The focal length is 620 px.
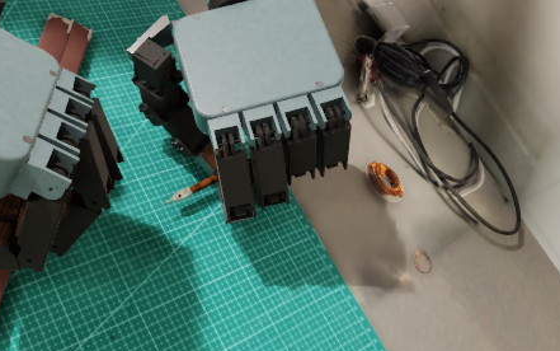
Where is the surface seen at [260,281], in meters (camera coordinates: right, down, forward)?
(-0.018, 0.085, 0.506)

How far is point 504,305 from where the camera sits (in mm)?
655

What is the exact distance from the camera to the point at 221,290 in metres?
0.482

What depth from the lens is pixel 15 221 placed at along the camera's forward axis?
1.094 ft

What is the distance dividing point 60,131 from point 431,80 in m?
0.512

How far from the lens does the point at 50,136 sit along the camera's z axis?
0.304 meters

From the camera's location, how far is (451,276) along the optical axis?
0.634 m

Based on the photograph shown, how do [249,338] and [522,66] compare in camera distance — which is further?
[522,66]

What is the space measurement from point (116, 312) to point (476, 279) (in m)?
0.379

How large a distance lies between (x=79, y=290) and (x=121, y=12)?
0.276 metres

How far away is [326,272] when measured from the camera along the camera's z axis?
0.548 metres

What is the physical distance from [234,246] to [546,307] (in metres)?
0.364

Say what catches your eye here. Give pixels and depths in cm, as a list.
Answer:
- white charger plug (389,29): 74.0 cm

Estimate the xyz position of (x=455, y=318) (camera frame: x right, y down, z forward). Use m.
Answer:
(0.157, 0.131, 0.609)

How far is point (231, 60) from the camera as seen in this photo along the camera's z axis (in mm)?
442

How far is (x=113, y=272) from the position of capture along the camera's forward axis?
1.441 feet
